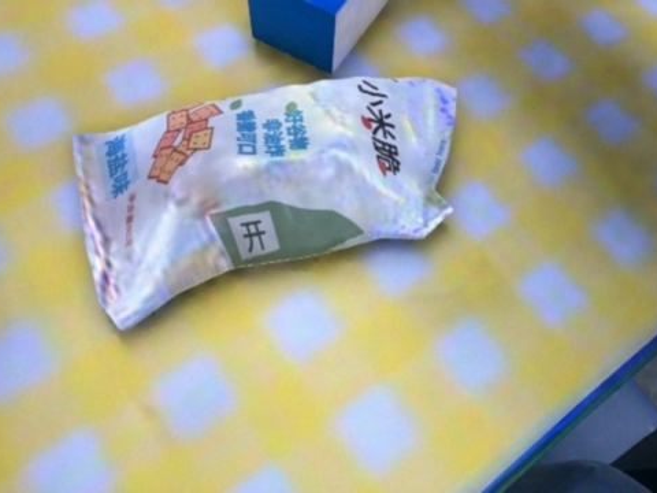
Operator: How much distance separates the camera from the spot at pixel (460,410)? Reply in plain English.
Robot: Maybe 21.7 centimeters.
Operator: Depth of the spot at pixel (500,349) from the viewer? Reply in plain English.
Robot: It's about 22.9 centimeters away.
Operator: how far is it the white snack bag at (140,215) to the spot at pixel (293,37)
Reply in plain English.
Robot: Close to 13.1 centimeters.
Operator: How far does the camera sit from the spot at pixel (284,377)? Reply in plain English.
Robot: 22.1 centimeters.
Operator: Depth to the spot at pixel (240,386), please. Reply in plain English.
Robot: It's 21.8 centimeters away.
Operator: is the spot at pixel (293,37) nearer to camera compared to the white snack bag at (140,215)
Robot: nope
